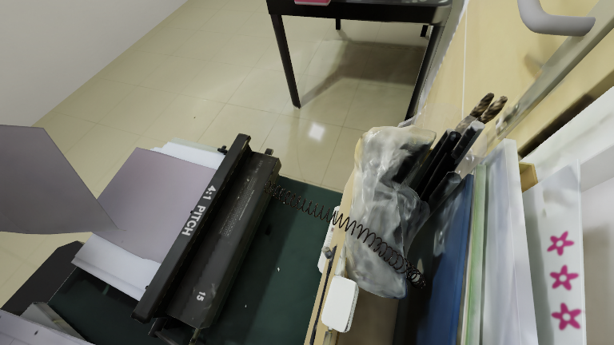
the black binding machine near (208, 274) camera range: 42cm.
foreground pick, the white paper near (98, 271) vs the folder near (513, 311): The folder.
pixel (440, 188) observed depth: 25cm.
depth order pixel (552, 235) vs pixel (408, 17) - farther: Pixel (408, 17).
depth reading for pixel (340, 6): 107cm.
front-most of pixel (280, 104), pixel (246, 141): Pixel (246, 141).
